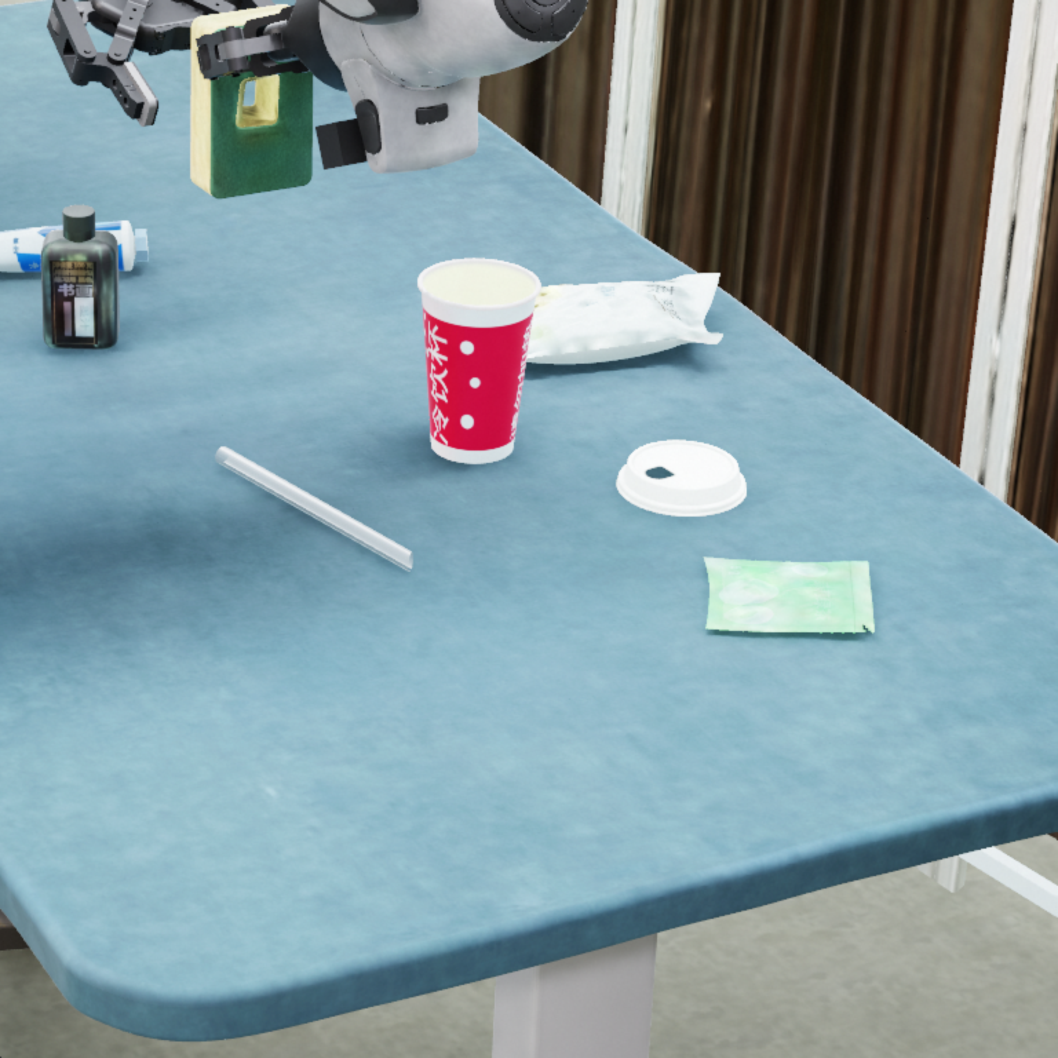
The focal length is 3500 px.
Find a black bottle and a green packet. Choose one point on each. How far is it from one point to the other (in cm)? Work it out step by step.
Black bottle: at (75, 306), depth ≈ 226.9 cm
Green packet: at (785, 608), depth ≈ 199.8 cm
Offset in the image plane ≈ 48.0 cm
Depth offset = 226.9 − 199.8 = 27.1 cm
Straight-line distance = √(offset in the image plane² + depth offset²) = √(48.0² + 27.1²) = 55.1 cm
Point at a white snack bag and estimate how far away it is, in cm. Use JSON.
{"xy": [579, 334], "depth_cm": 228.1}
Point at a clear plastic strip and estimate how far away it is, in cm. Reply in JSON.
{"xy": [368, 535], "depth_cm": 205.2}
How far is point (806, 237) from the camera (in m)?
3.065
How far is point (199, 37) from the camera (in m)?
2.054
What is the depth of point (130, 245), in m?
2.387
